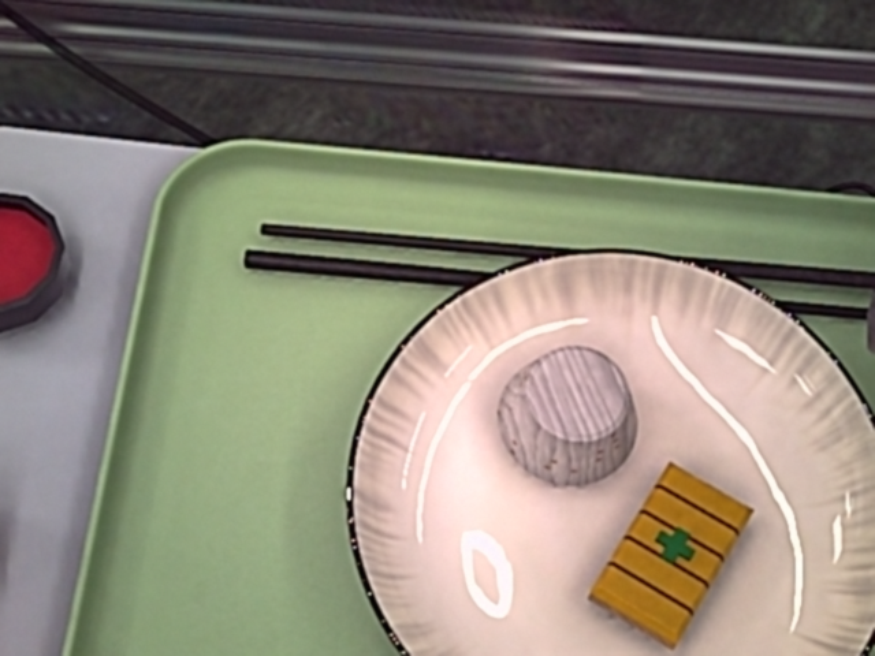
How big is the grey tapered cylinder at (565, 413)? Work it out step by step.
True size: about 4.8 cm
Opposite edges: (537, 358), (599, 480)
Apparent size = sqrt((599 - 537)^2 + (480 - 358)^2) = 137 px
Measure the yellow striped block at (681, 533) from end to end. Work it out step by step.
True size: about 5.4 cm
Opposite edges: (629, 624), (710, 484)
Apparent size = sqrt((710 - 629)^2 + (624 - 484)^2) = 162 px
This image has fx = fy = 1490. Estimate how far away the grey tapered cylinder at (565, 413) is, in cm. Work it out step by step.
Distance = focal length * true size / apparent size = 1490 * 4.8 / 137 = 52.2 cm
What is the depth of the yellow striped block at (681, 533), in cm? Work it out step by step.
Distance = focal length * true size / apparent size = 1490 * 5.4 / 162 = 49.7 cm
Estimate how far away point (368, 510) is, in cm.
48.8
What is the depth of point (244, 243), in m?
0.558
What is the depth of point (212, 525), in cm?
50.7
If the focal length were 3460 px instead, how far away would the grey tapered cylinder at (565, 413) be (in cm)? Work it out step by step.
Distance = focal length * true size / apparent size = 3460 * 4.8 / 137 = 121.2 cm
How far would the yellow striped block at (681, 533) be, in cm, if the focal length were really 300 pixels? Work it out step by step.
Distance = focal length * true size / apparent size = 300 * 5.4 / 162 = 10.0 cm
